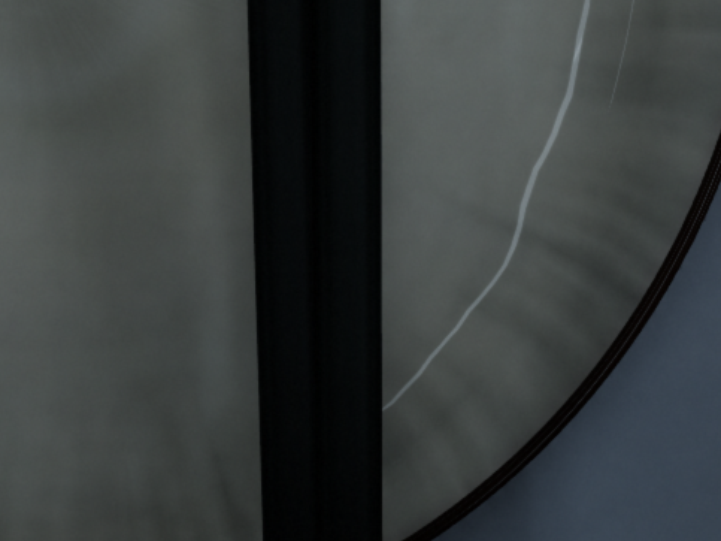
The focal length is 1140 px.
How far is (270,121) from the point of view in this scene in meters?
0.091

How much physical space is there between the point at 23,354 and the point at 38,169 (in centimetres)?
2.5

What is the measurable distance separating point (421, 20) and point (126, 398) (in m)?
0.064

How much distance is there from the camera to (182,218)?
153 mm

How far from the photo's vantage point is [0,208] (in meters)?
0.153

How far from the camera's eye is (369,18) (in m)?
0.089

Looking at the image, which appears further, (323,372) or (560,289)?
(560,289)

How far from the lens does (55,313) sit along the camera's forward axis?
0.506ft

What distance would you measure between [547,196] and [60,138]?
0.213 ft

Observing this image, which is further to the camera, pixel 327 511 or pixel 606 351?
pixel 606 351

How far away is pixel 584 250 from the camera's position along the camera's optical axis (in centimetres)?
14.0

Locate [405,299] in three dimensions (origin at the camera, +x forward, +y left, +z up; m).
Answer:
(0.149, -0.006, -0.004)

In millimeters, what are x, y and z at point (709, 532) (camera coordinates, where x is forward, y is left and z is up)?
(168, -51, -38)

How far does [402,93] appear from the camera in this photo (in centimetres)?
14.9

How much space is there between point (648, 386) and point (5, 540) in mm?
92

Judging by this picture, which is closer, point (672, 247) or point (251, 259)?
point (672, 247)

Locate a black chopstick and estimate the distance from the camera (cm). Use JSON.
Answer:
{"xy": [360, 102], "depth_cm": 9.0}

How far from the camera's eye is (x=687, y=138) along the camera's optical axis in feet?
0.432
